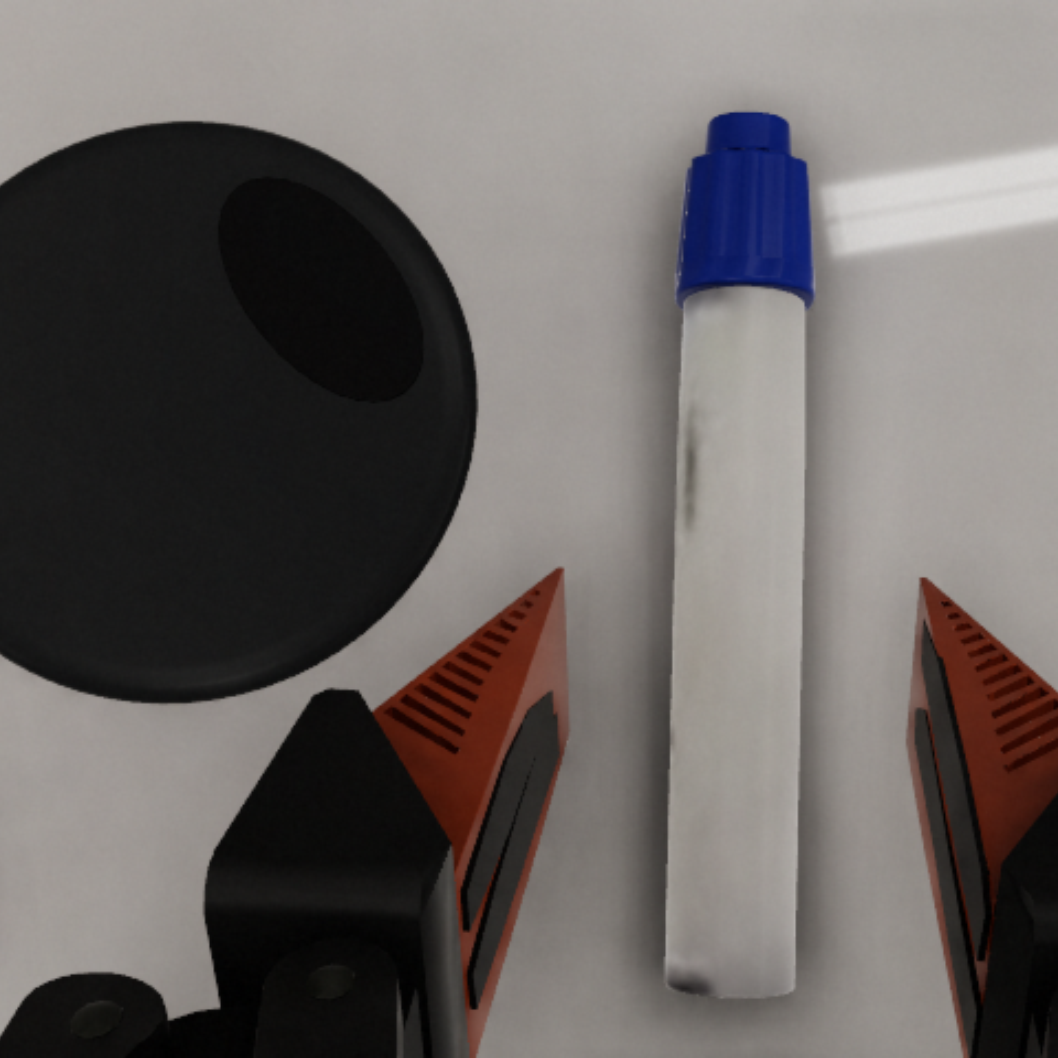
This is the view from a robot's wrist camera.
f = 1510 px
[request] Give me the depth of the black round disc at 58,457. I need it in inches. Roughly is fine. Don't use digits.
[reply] Nine inches.
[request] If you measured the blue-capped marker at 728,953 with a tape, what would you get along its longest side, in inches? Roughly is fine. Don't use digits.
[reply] Five inches.
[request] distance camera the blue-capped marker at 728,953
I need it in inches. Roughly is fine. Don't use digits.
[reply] Eight inches.
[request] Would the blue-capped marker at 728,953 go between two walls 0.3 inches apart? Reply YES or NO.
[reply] NO.
